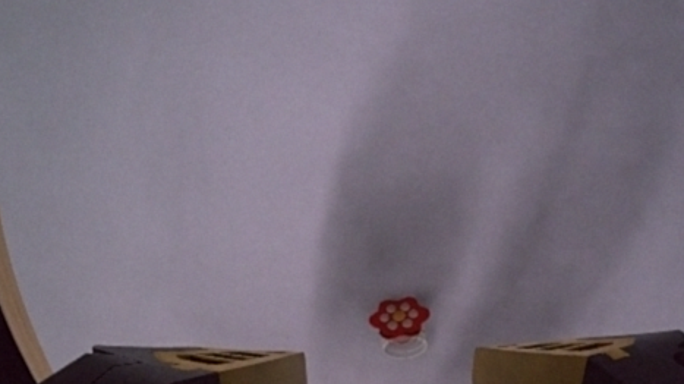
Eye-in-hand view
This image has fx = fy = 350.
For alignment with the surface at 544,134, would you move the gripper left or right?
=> Right.
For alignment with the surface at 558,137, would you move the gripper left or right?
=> Right.
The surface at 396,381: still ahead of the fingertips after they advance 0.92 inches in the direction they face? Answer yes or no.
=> Yes.
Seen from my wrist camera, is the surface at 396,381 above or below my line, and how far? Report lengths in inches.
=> Down by 1.5 inches.
